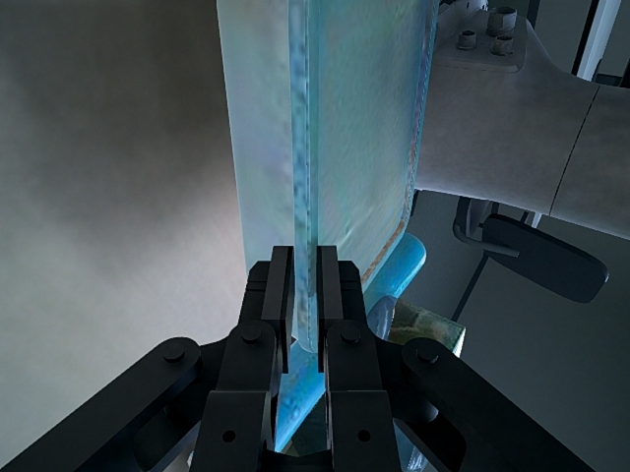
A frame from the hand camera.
<question>distance camera the point at (133, 247)
Report lengths in inches. Leave out the unit.</question>
<answer>8.0</answer>
<question>What's the depth to the point at (230, 286), in inches? Leave out the unit.</question>
<answer>10.9</answer>
<question>Say the depth of the point at (190, 283). Report lengths in inches. Leave out the unit.</question>
<answer>9.6</answer>
<question>Give the depth of the point at (322, 265) relative to the camera. Report lengths in inches. Leave out the unit.</question>
<answer>5.5</answer>
<question>At what distance from the camera does the point at (339, 437) appear, in inches? Leave out the unit.</question>
<answer>3.3</answer>
